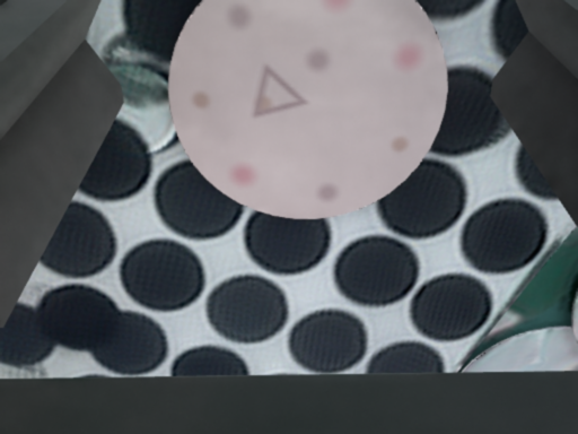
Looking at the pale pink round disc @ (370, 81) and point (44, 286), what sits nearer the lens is the pale pink round disc @ (370, 81).
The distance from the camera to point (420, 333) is 6.1 inches.
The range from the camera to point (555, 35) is 3.4 inches.
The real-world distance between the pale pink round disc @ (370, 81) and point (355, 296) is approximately 1.9 inches.
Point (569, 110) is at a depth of 3.4 inches.
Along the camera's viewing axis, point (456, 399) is 1.0 inches out.
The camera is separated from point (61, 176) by 3.2 inches.
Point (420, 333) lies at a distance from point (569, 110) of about 3.1 inches.
